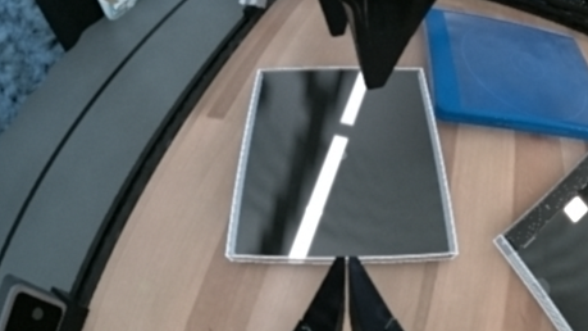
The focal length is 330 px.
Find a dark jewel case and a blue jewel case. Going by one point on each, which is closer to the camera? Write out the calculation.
Dark jewel case: at (378, 200), depth ≈ 18.5 cm
Blue jewel case: at (541, 89), depth ≈ 23.1 cm
Comparison: 18.5 < 23.1
Closer: dark jewel case
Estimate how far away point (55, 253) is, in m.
0.876
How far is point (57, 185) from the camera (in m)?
1.027
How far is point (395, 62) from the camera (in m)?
0.163
